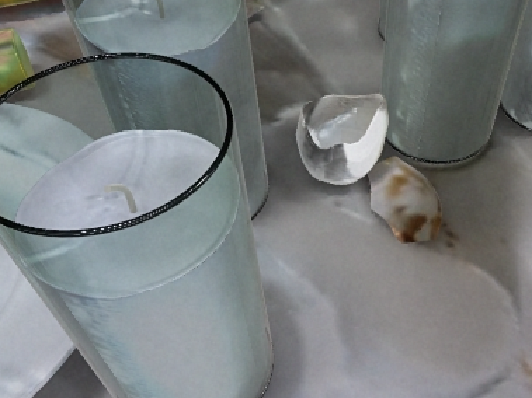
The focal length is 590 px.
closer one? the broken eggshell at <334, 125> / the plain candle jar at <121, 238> The plain candle jar.
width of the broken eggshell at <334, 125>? 4.7 cm.
